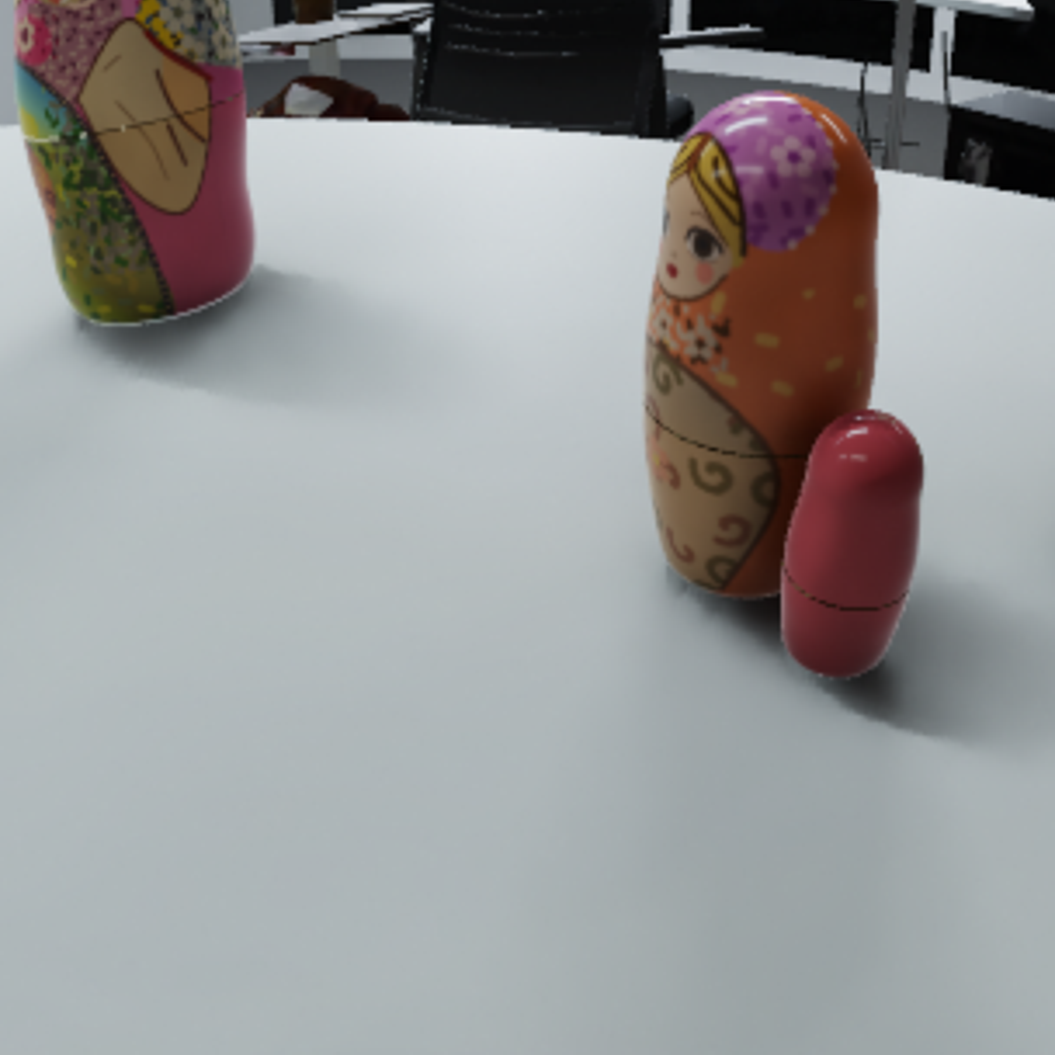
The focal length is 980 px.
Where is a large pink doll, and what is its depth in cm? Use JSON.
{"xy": [168, 206], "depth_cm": 27.8}
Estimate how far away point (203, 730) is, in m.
0.156
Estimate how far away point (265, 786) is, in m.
0.147
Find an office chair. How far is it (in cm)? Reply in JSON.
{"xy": [581, 46], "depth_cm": 144.6}
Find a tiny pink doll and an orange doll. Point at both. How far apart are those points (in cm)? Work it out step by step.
Tiny pink doll: pixel (810, 643), depth ≈ 16.4 cm
Orange doll: pixel (799, 262), depth ≈ 14.5 cm
Difference in the image plane ≈ 6.1 cm
Depth difference = 16.4 − 14.5 = 1.9 cm
Straight-line distance = √(difference in the image plane² + depth difference²) = √(6.1² + 1.9²) = 6.4 cm
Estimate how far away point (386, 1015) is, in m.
0.115
